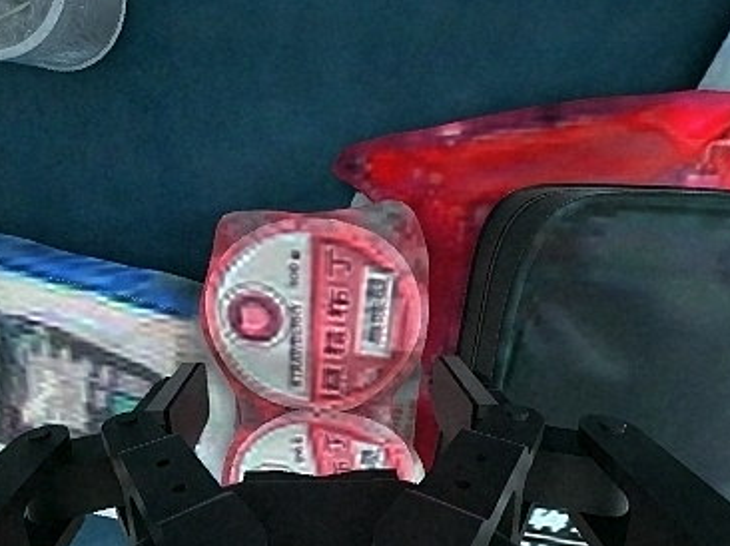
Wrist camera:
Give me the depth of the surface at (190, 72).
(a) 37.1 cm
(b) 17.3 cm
(b)
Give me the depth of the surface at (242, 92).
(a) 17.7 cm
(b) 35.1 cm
(a)
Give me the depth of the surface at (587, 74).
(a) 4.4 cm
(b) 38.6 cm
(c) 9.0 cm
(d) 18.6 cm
(d)
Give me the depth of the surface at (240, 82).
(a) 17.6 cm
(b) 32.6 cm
(a)
